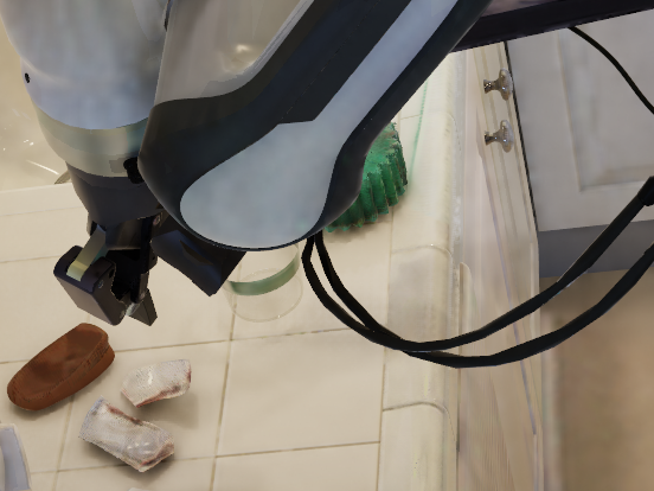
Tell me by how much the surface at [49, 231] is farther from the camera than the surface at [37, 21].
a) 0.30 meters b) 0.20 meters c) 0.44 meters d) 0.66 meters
d

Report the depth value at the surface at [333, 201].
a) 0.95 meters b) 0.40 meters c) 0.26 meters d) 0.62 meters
a

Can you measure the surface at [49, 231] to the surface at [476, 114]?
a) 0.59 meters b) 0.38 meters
a

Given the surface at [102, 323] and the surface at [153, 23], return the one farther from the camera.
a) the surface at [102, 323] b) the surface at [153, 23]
a

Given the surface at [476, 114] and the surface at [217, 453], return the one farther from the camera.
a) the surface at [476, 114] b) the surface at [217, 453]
a

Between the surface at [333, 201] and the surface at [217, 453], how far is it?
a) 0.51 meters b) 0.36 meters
a

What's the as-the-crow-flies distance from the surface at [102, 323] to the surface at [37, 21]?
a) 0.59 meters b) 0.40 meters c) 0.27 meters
a

